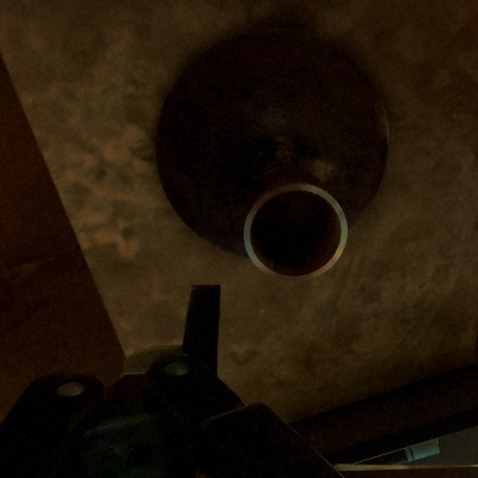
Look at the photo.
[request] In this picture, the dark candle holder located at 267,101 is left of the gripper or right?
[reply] left
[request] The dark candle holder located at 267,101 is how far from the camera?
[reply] about 9.9in
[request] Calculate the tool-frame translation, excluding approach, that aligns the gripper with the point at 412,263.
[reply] right 2.0in, down 1.4in
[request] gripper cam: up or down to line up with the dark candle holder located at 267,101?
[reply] up
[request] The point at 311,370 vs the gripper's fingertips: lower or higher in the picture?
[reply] lower
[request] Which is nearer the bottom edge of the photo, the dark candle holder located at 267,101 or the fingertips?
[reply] the fingertips
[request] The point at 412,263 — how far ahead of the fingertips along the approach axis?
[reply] about 4.5in
